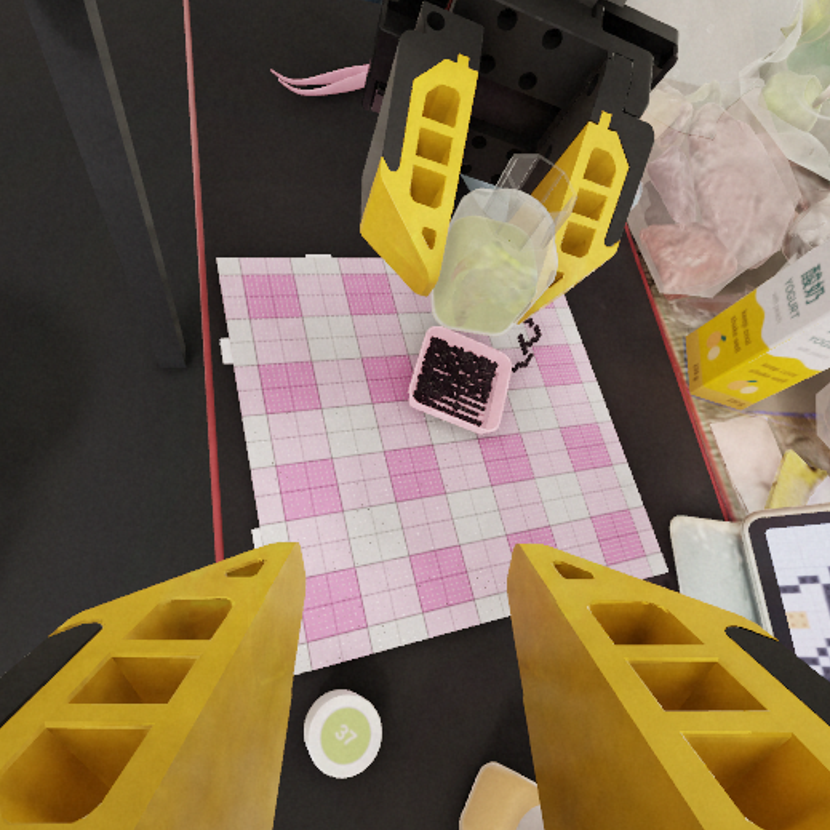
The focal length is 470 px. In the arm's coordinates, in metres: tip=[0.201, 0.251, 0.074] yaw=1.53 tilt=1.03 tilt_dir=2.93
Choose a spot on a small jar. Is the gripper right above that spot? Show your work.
Small jar: pixel (485, 288)
Going straight down, the gripper lands at: (323, 602)
Offset right in the image ≈ 0.035 m
Offset up in the image ≈ 0.093 m
Image right, in the arm's axes = (cos(yaw), sin(yaw)) = (cos(1.53), sin(1.53)) = (0.041, 0.999)
Image up, in the arm's axes = (-sin(yaw), cos(yaw)) = (-0.999, 0.041)
Move = offset right · image right + offset up · image up = 0.035 · (0.041, 0.999) + 0.093 · (-0.999, 0.041) = (-0.091, 0.039) m
Target = tip + move = (0.201, 0.251) + (-0.091, 0.039) = (0.110, 0.290) m
Distance to move = √((-0.091)² + 0.039²) = 0.099 m
Lined up (within 0.02 m)? 0.099 ≥ 0.02, so no
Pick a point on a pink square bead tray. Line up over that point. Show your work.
Pink square bead tray: pixel (490, 413)
Going straight down, the gripper lands at: (323, 602)
Offset right in the image ≈ 0.086 m
Offset up in the image ≈ 0.102 m
Image right, in the arm's axes = (cos(yaw), sin(yaw)) = (cos(1.53), sin(1.53)) = (0.041, 0.999)
Image up, in the arm's axes = (-sin(yaw), cos(yaw)) = (-0.999, 0.041)
Move = offset right · image right + offset up · image up = 0.086 · (0.041, 0.999) + 0.102 · (-0.999, 0.041) = (-0.098, 0.090) m
Target = tip + move = (0.201, 0.251) + (-0.098, 0.090) = (0.103, 0.341) m
Distance to move = √((-0.098)² + 0.090²) = 0.133 m
Lined up before the move (within 0.02 m)? 0.133 ≥ 0.02, so no
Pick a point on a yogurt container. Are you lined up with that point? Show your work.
Yogurt container: pixel (734, 367)
Going straight down, the gripper lands at: (323, 602)
Offset right in the image ≈ 0.241 m
Offset up in the image ≈ 0.142 m
Image right, in the arm's axes = (cos(yaw), sin(yaw)) = (cos(1.53), sin(1.53)) = (0.041, 0.999)
Image up, in the arm's axes = (-sin(yaw), cos(yaw)) = (-0.999, 0.041)
Move = offset right · image right + offset up · image up = 0.241 · (0.041, 0.999) + 0.142 · (-0.999, 0.041) = (-0.132, 0.247) m
Target = tip + move = (0.201, 0.251) + (-0.132, 0.247) = (0.069, 0.498) m
Distance to move = √((-0.132)² + 0.247²) = 0.280 m
Lined up (within 0.02 m)? 0.280 ≥ 0.02, so no
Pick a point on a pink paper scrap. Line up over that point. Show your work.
Pink paper scrap: pixel (739, 450)
Going straight down, the gripper lands at: (323, 602)
Offset right in the image ≈ 0.272 m
Offset up in the image ≈ 0.103 m
Image right, in the arm's axes = (cos(yaw), sin(yaw)) = (cos(1.53), sin(1.53)) = (0.041, 0.999)
Image up, in the arm's axes = (-sin(yaw), cos(yaw)) = (-0.999, 0.041)
Move = offset right · image right + offset up · image up = 0.272 · (0.041, 0.999) + 0.103 · (-0.999, 0.041) = (-0.092, 0.276) m
Target = tip + move = (0.201, 0.251) + (-0.092, 0.276) = (0.109, 0.527) m
Distance to move = √((-0.092)² + 0.276²) = 0.291 m
Lined up before the move (within 0.02 m)? 0.291 ≥ 0.02, so no
